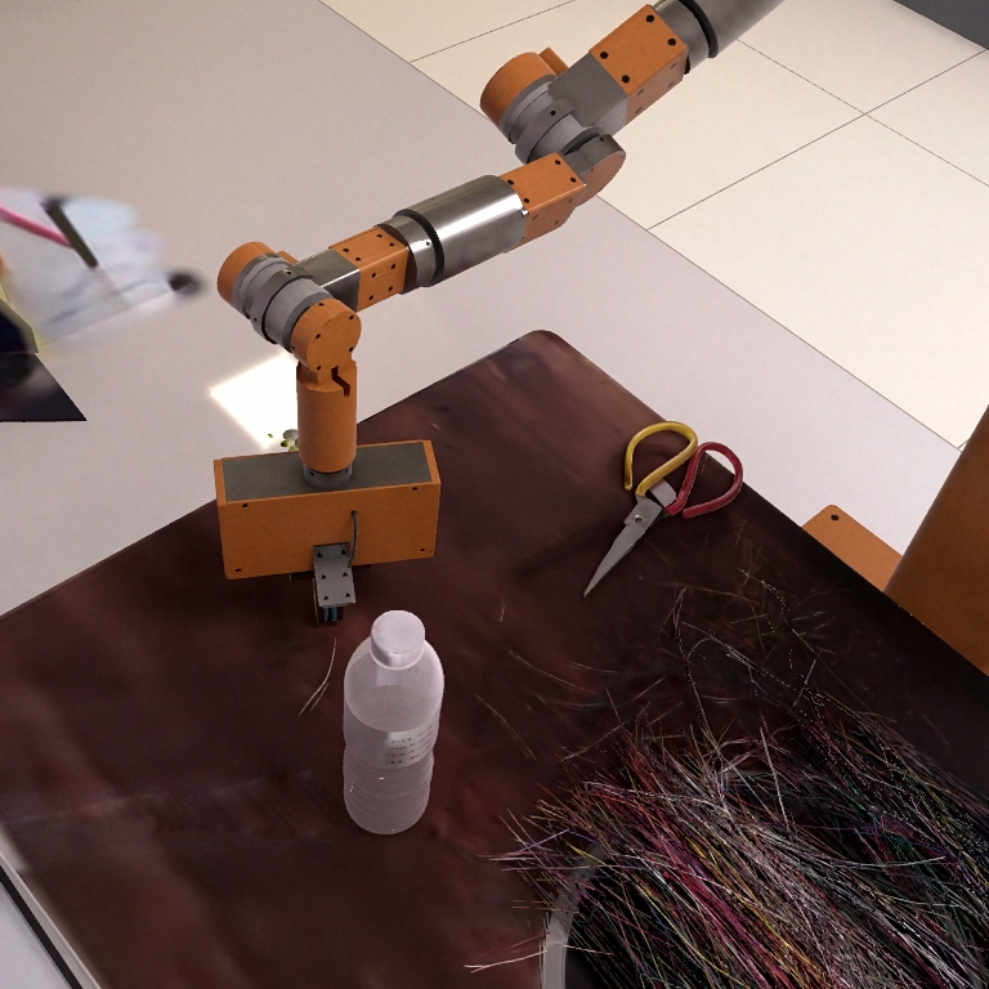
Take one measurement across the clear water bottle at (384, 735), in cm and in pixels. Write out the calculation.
Actual span ~ 6.1 cm
Endpoints: (343, 733), (436, 739)
Span in the image = sqrt((436 - 343)**2 + (739 - 733)**2) = 93 px
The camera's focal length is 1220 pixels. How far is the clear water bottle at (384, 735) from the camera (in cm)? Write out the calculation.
Distance from the camera = focal length * actual span / span in the image = 1220 * 6.1 / 93 = 80.0 cm
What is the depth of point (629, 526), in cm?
109.4
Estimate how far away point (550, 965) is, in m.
0.837
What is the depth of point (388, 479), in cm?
87.3
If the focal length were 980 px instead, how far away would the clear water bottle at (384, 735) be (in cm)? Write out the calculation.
Distance from the camera = focal length * actual span / span in the image = 980 * 6.1 / 93 = 64.3 cm
